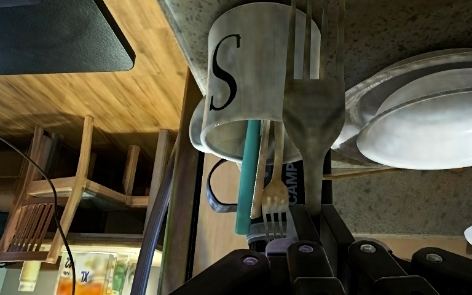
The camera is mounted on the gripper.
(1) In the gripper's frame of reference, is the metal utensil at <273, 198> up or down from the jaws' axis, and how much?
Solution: down by 5.7cm
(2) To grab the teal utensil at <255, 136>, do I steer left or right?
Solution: left
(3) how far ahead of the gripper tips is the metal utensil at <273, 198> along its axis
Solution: 17.4cm
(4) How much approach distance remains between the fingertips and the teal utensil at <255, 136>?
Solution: 16.9cm
